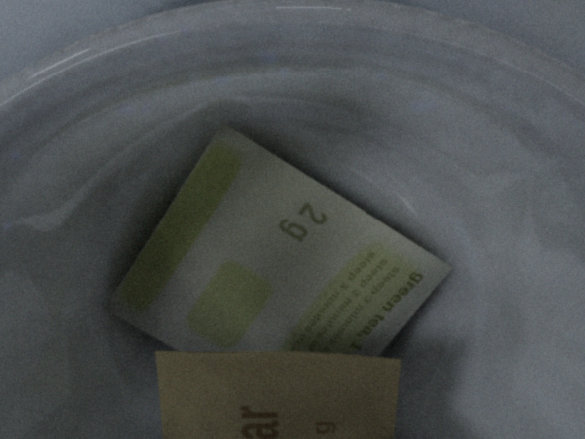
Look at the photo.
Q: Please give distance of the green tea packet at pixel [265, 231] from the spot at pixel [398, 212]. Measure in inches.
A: 1.3 in
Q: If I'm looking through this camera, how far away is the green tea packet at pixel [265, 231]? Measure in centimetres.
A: 15.3 cm
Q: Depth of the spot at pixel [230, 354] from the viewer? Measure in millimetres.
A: 122 mm
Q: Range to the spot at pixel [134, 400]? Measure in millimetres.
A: 167 mm
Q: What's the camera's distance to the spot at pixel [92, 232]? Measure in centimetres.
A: 14.9 cm
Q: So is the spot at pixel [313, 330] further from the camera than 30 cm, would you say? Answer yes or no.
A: No
